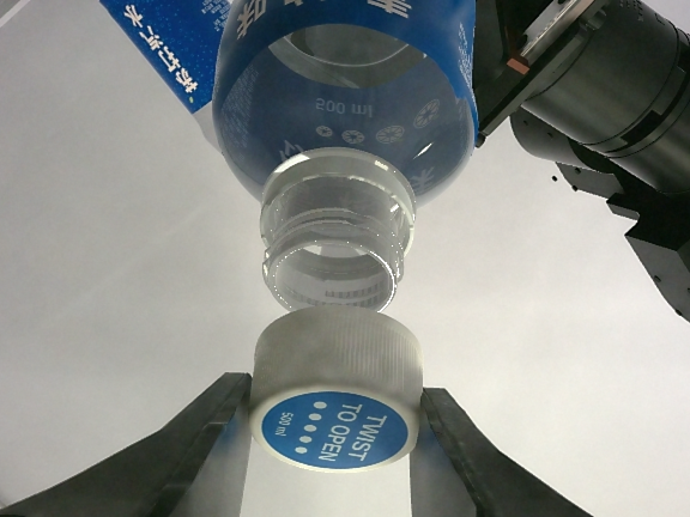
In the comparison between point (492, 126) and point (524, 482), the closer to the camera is point (524, 482).
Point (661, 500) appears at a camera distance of 0.877 m.
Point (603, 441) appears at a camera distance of 0.847 m.
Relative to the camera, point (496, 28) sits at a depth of 0.272 m.
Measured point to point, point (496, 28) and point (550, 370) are 0.597 m apart.
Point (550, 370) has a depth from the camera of 0.814 m.
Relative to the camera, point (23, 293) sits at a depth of 0.795 m.
